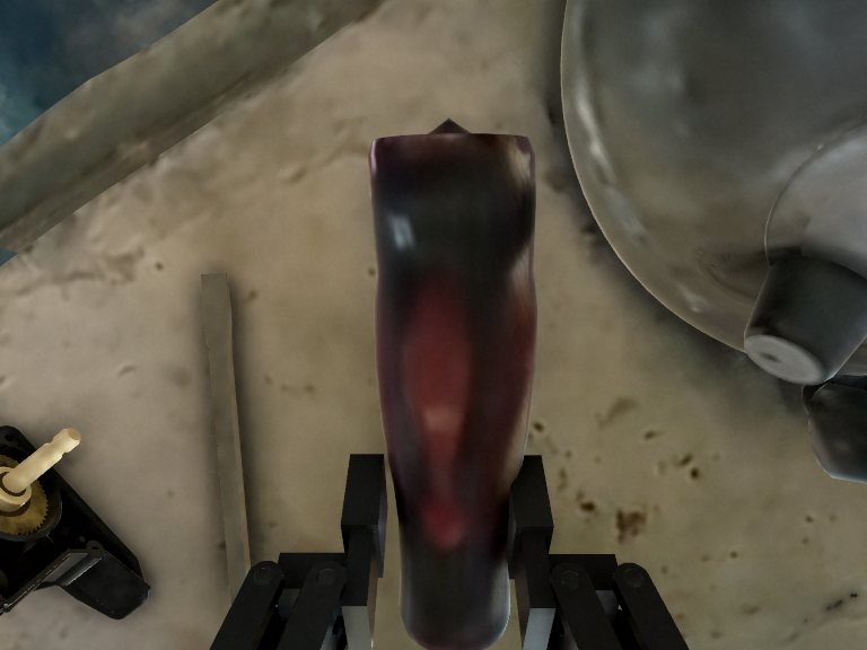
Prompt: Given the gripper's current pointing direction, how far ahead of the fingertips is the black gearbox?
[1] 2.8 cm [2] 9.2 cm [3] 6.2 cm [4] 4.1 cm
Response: 1

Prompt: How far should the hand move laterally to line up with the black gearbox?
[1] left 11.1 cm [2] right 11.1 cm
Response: 1

